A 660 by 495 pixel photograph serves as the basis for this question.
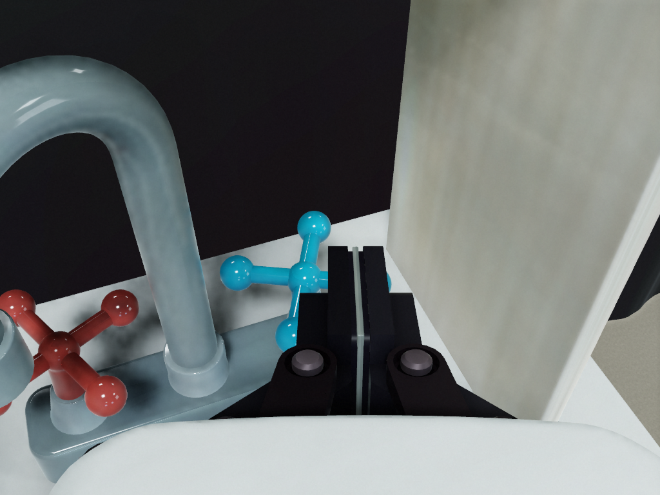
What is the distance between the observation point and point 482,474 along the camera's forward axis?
10.5 centimetres

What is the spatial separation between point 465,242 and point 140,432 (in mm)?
170

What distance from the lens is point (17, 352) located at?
17.5cm

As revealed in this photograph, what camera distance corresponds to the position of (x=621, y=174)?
0.172 m

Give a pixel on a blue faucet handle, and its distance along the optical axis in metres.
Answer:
(299, 278), 0.251 metres

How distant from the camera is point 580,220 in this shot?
192 mm

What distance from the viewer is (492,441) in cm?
11.1

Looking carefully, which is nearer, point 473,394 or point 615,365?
point 473,394

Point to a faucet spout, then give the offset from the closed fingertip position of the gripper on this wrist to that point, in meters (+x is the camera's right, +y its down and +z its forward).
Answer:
(72,105), offset (-0.062, -0.043, -0.037)

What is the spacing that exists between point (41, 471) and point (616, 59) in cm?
23.8

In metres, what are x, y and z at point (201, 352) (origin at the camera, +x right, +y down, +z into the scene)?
(-0.045, 0.037, 0.251)

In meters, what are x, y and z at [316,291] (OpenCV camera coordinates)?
(-0.005, 0.016, 0.255)

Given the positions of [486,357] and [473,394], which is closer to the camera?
[473,394]

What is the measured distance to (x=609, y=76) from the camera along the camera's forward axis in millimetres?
167

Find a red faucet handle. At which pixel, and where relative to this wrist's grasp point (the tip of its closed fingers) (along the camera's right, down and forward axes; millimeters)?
(60, 367), offset (-94, 27, 39)

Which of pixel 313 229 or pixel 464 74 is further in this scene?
pixel 313 229

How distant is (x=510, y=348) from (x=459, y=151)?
0.071 m

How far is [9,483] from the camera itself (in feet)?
0.866

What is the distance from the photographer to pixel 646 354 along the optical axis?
126.7 cm
